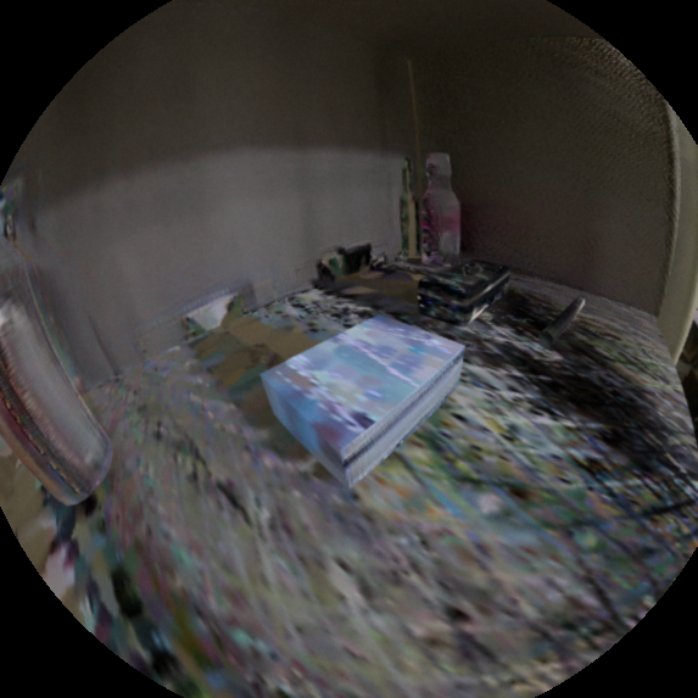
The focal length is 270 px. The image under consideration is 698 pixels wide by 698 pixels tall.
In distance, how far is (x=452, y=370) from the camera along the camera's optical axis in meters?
0.094

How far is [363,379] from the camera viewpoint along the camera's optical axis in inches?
3.32

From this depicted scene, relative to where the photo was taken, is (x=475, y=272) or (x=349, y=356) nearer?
(x=349, y=356)

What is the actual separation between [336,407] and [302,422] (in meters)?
0.011

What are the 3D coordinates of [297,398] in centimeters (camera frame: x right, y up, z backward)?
(-1.5, -1.5, -7.9)

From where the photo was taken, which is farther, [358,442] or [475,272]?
[475,272]

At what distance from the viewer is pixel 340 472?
0.228ft

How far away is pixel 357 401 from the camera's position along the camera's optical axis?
0.249 ft

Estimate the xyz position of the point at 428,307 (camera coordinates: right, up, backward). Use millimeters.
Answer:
(48, 25, -158)

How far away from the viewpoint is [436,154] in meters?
0.219

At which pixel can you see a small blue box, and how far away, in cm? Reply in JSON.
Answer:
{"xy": [358, 423], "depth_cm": 6.8}

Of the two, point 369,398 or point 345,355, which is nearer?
point 369,398

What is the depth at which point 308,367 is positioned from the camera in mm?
93

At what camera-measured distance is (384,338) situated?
0.347ft

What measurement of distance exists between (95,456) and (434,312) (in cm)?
18.8

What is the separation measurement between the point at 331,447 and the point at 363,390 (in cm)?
2.1

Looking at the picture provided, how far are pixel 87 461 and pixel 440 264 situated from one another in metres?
0.320

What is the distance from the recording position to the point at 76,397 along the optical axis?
68 mm

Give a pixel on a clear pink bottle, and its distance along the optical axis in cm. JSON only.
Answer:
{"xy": [445, 252], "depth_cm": 26.5}
